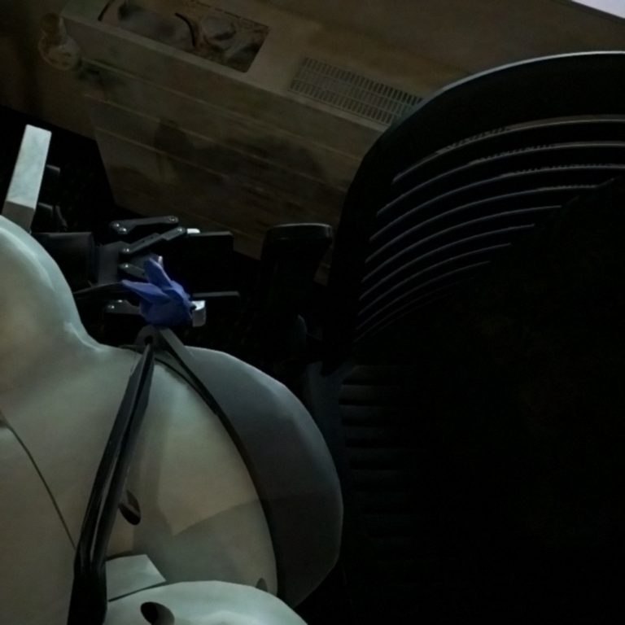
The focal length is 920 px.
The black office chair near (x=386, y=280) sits eighty-six centimetres from the camera.
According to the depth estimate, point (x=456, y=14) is one hundred two centimetres from the camera.
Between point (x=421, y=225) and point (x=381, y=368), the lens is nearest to point (x=421, y=225).
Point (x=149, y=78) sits one hundred fifteen centimetres from the camera.
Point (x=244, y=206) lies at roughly one hundred thirty-four centimetres from the camera.
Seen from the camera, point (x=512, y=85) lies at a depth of seventy-six centimetres.
